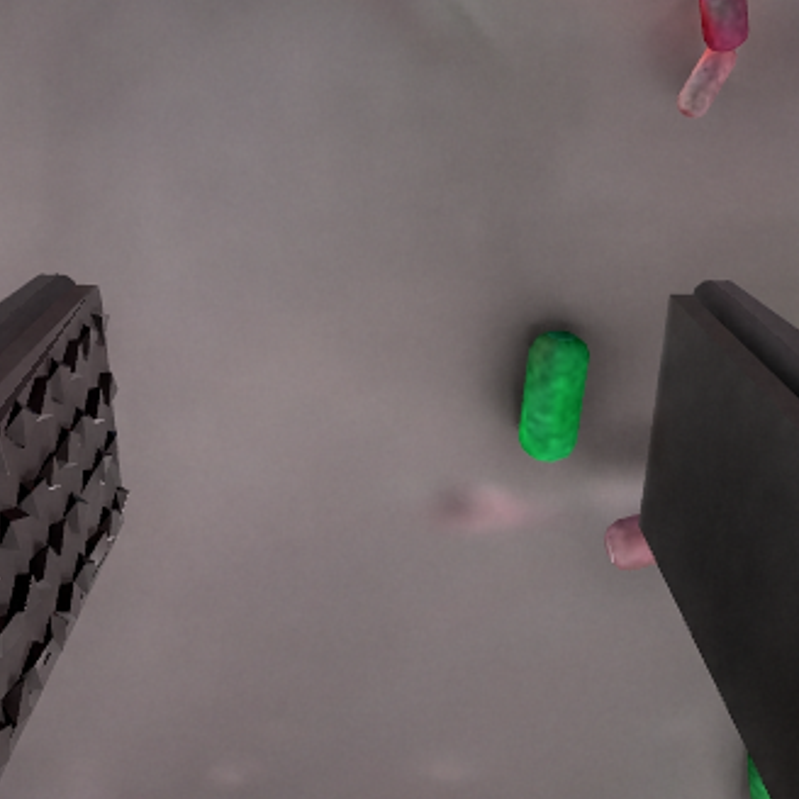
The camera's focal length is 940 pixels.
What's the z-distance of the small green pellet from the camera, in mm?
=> 146 mm
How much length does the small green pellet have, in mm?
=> 21 mm
